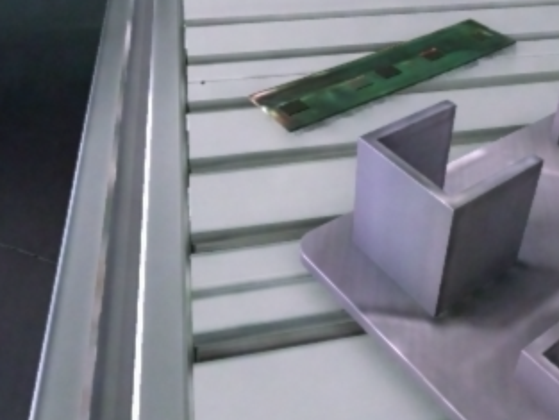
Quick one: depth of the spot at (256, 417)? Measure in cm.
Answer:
16.3
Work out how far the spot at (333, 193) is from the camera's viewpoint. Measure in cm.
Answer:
22.5
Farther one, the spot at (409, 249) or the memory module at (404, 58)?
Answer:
memory module at (404, 58)
